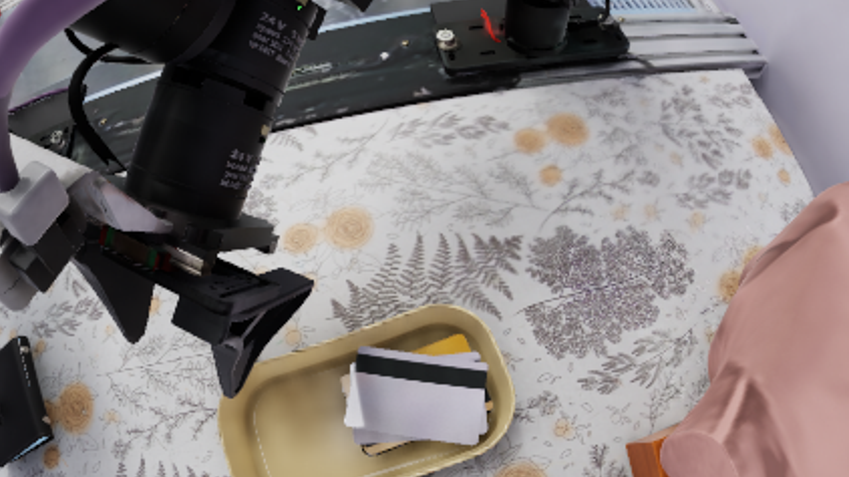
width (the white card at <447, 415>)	53 mm
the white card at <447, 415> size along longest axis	84 mm
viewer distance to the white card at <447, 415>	287 mm
